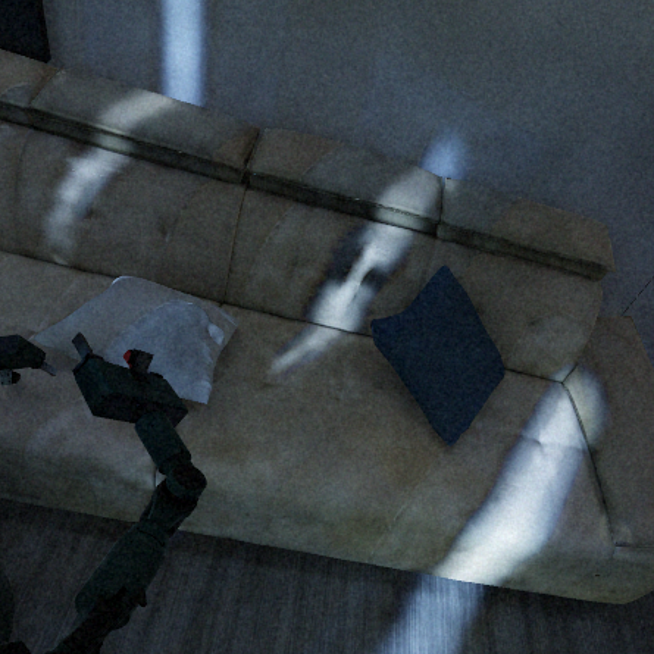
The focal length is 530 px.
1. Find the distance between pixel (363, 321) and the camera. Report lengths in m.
1.75 m
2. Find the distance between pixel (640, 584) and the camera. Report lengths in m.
1.46 m
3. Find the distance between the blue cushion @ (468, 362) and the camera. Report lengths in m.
1.51 m
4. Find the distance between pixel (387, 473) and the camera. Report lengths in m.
1.37 m
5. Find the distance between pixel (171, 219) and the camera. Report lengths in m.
1.65 m
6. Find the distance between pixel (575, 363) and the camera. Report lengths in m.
1.78 m
